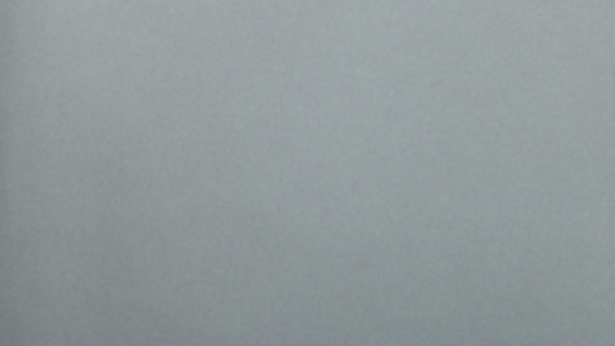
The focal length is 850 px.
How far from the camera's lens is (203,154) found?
67mm

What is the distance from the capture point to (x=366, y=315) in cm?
6.3

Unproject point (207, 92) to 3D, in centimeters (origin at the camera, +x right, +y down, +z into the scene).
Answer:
(-0.8, -0.6, 6.7)

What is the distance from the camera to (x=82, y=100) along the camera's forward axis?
6.9 cm

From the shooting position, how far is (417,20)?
6.4 centimetres

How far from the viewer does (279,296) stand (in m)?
0.064

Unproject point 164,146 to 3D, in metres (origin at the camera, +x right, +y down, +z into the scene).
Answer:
(-0.011, -0.002, 0.068)

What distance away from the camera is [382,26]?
0.213 ft

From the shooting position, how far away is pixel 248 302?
0.065 metres

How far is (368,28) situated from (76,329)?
0.032 meters

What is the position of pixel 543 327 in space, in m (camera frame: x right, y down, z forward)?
(0.017, 0.011, 0.060)

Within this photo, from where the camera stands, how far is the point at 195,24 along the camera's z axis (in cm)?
6.8

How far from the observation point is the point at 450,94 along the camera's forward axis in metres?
0.063
